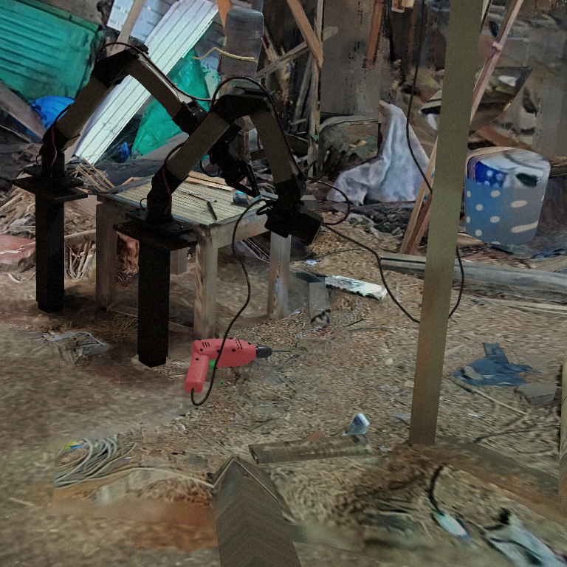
How far does the grey stone at (545, 394) lie from the point of view of this shot? (in centimeters) Return JSON.
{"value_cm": 357}
How far does the blue scrap at (480, 370) lie from the point of view of this shot? (in centimeters) Return JSON.
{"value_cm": 374}
How far does the weathered plank at (323, 446) lie from the point of view of this shot? (in centimeters) Return JSON.
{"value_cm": 318}
How far does pixel (189, 389) lie from the point of view of this shot? (in centimeters) Return JSON.
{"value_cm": 353}
